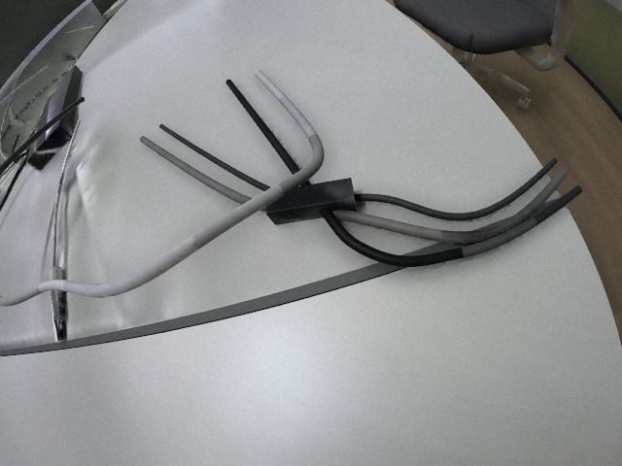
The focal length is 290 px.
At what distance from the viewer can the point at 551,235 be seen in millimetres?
107

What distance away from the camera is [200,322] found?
0.425ft

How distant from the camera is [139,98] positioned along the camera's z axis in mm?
241

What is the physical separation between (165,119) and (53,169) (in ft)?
0.62

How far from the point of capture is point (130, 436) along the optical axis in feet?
0.36

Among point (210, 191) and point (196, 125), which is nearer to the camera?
point (210, 191)

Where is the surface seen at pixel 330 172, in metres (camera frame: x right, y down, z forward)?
(0.010, -0.031, 0.147)

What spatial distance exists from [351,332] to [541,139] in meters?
1.27

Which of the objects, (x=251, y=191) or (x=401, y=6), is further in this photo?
(x=401, y=6)

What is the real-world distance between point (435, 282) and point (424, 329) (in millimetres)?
21

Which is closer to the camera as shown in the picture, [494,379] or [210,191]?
[494,379]

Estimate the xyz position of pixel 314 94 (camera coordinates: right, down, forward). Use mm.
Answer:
(2, -90, 176)

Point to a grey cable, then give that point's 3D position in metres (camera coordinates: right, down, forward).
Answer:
(258,201), at (-0.022, -0.013, 0.122)

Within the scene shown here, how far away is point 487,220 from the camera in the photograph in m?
0.12

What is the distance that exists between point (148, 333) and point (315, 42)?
0.790 ft

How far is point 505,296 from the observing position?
10.3cm

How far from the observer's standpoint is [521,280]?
4.10 inches

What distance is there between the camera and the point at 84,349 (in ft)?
0.46
